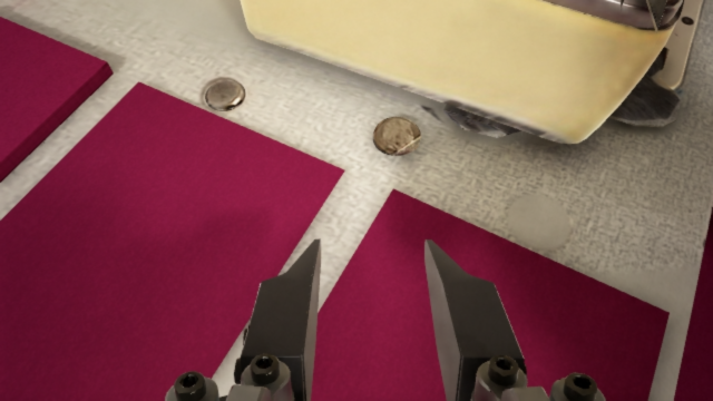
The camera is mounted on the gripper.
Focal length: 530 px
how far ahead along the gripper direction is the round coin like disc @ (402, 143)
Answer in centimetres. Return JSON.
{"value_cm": 9.3}
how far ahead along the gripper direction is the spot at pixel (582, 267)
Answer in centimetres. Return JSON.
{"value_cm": 4.4}
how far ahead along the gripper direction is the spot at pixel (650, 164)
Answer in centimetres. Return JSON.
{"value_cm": 8.8}
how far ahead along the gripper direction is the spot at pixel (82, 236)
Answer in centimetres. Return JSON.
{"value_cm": 5.4}
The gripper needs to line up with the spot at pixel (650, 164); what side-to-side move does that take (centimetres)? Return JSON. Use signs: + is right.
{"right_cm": 13.2}
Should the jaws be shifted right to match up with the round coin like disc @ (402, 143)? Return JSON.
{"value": true}
